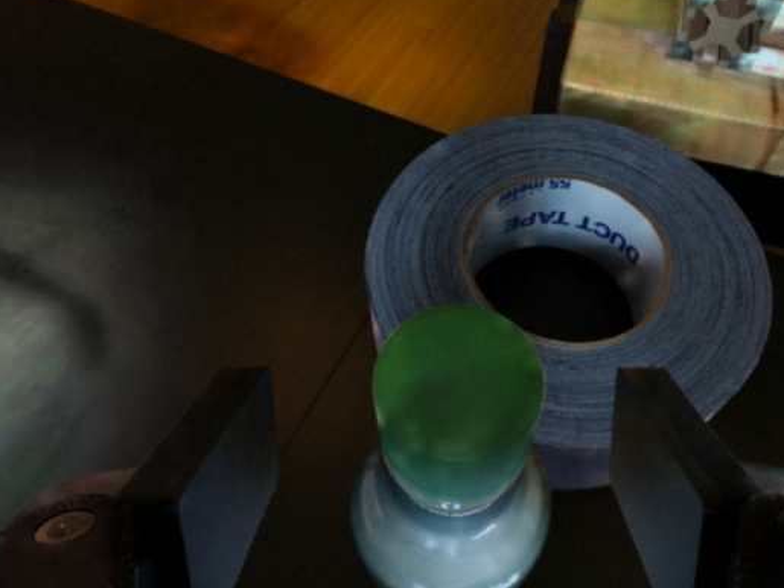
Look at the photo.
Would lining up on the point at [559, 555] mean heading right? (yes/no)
Yes
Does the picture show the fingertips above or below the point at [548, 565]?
In the picture, the fingertips are above the point at [548, 565].
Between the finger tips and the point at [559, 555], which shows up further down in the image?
The point at [559, 555] is further down in the image.
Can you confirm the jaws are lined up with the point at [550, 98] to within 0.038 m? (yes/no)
No
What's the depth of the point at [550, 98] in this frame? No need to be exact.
Estimated at 0.42 m.
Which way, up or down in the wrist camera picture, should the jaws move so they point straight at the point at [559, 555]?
Go down.
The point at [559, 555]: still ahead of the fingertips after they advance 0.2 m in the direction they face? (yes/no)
No
